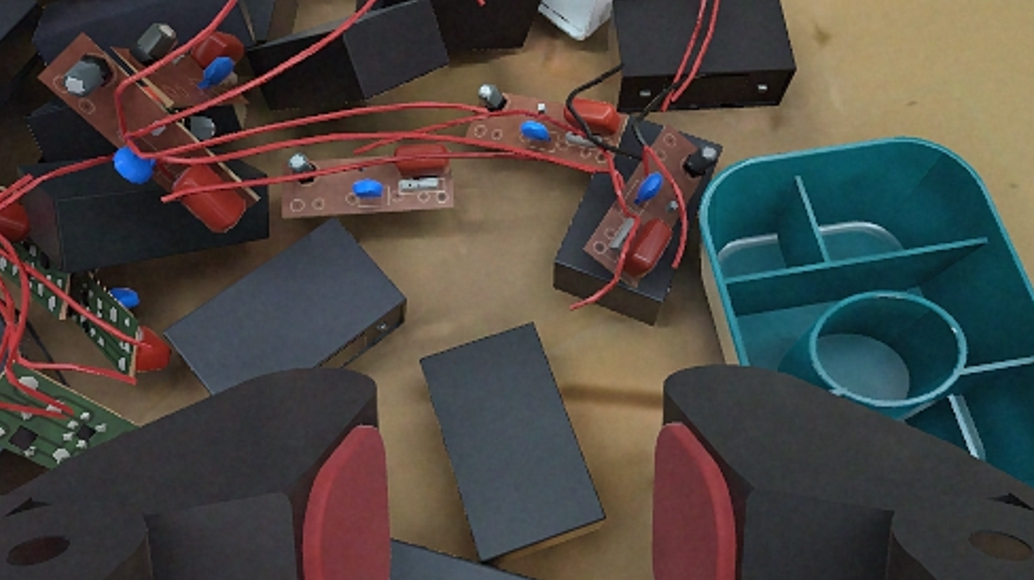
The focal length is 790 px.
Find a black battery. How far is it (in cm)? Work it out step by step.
Pixel: (532, 464)
Edge pixels: (476, 341), (545, 548)
Span in pixels = √((545 - 476)² + (548 - 341)²) = 218 px
Real span ≈ 4.8 cm
Distance from the camera = focal length · real span / span in pixels = 790 · 4.8 / 218 = 17.4 cm
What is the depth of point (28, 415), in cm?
14.9
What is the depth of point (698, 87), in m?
0.221
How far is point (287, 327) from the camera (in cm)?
18.2
